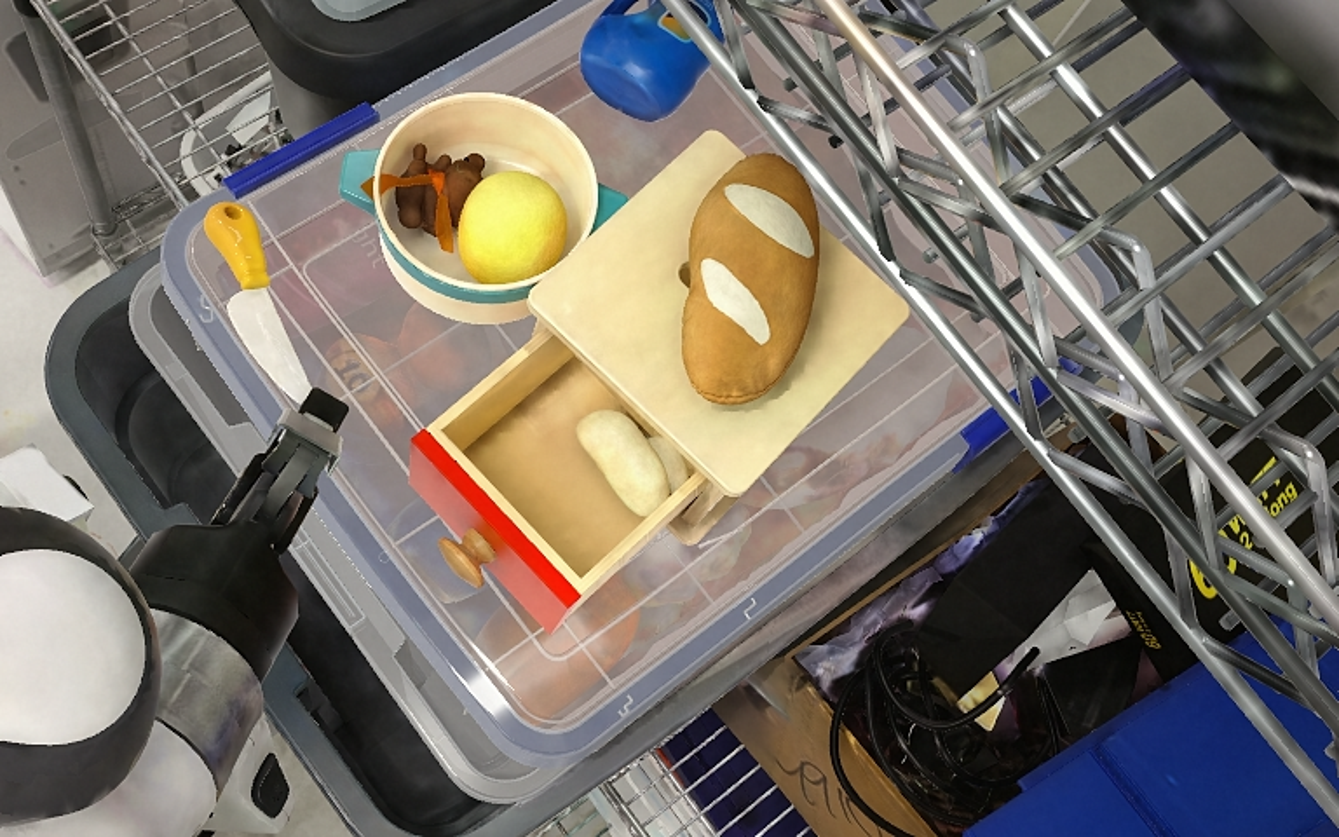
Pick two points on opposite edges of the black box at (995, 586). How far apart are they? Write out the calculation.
Real span: about 5.7 cm
Endpoints: (970, 561), (1037, 628)
Apparent span = sqrt((1037 - 970)^2 + (628 - 561)^2) = 95 px
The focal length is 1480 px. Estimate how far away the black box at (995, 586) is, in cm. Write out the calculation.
Distance from the camera = focal length * real span / apparent span = 1480 * 5.7 / 95 = 88.8 cm
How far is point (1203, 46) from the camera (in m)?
0.363
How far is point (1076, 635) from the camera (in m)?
1.039
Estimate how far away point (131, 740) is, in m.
0.472
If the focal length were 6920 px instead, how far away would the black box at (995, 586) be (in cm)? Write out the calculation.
Distance from the camera = focal length * real span / apparent span = 6920 * 5.7 / 95 = 415.2 cm
